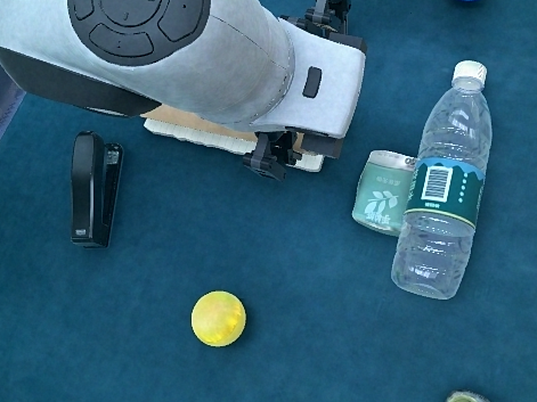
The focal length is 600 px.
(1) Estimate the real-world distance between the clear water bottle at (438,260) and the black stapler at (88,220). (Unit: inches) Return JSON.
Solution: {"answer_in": 14.0}
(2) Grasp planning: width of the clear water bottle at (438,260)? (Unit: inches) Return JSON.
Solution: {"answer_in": 2.5}
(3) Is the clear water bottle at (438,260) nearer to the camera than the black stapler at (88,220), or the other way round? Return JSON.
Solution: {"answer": "clear water bottle"}
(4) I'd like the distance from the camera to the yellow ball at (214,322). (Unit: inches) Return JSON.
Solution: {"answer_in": 21.6}
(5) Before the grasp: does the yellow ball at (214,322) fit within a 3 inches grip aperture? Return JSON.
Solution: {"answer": true}
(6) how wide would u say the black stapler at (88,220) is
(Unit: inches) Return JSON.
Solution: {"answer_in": 2.1}
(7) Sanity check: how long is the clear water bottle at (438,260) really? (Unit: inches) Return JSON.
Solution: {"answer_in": 8.5}
